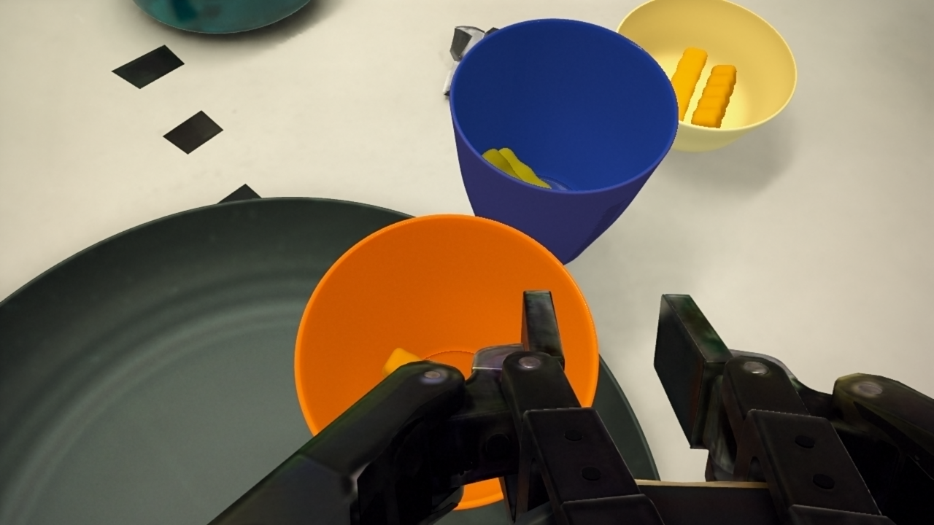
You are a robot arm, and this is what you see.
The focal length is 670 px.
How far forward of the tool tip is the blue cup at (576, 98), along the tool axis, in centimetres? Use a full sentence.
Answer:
Only counting the approach direction, the blue cup at (576, 98) is forward of the fingertip plane by 12.0 centimetres.
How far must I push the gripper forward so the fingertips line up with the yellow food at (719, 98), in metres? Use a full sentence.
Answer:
In the gripper's forward direction, the gap from the tips to the yellow food at (719, 98) measures 0.151 metres.
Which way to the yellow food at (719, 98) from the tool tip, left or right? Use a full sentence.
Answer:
From the hand's current position, the yellow food at (719, 98) is to the right.
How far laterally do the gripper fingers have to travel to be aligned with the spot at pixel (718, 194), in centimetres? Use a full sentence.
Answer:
Compared with the fingertips, the spot at pixel (718, 194) sits off to the side by 7.6 centimetres right.
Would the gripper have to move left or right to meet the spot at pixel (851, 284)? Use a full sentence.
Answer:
Relative to the gripper, the spot at pixel (851, 284) is on the right.
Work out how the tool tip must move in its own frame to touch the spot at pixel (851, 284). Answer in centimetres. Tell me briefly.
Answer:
Move 12.7 centimetres right, 3.2 centimetres down and 11.3 centimetres forward.
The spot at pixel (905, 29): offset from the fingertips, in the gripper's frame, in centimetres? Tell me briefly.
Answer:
Move 19.6 centimetres right, 7.0 centimetres up and 23.5 centimetres forward.
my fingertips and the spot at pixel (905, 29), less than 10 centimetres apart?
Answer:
no
